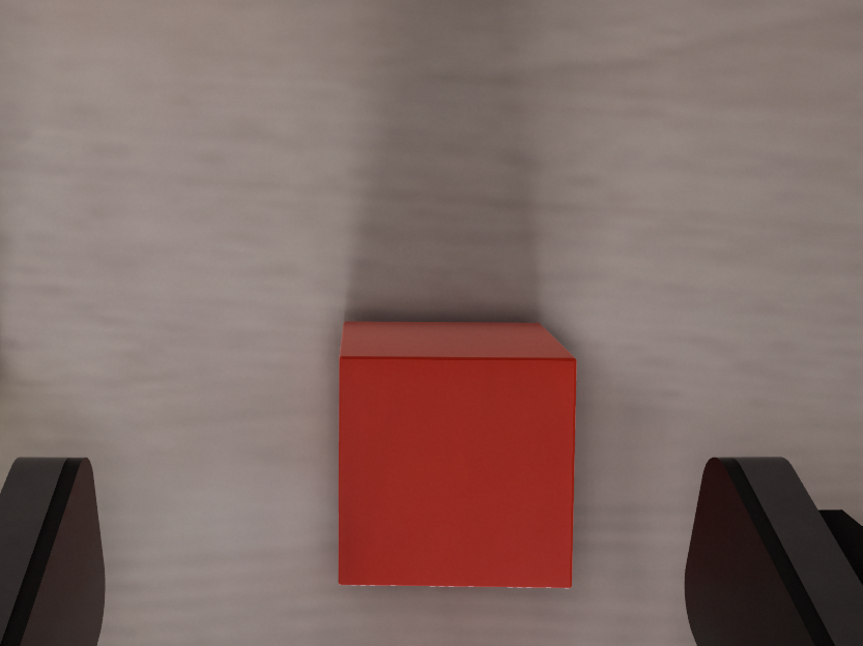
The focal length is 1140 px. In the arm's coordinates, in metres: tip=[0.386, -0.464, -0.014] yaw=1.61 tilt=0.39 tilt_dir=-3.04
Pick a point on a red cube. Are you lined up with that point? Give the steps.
Red cube: pixel (452, 514)
Going straight down, the gripper lands at: (391, 462)
Error right in the picture: about 0.008 m
Error up in the picture: about -0.006 m
Picture right, in the arm's axes = (cos(yaw), sin(yaw)) = (cos(1.61), sin(1.61)) = (-0.039, 0.999)
Picture up, in the arm's axes = (-sin(yaw), cos(yaw)) = (-0.999, -0.039)
Move = error right * picture right + error up * picture up = 0.008 * (-0.039, 0.999) + (-0.006) * (-0.999, -0.039) = (0.006, 0.008) m
Target = tip + move = (0.386, -0.464) + (0.006, 0.008) = (0.392, -0.456) m
Length of the move = sqrt(0.006^2 + 0.008^2) = 0.010 m
Lined up (within 0.02 m)? 0.010 < 0.02, so yes
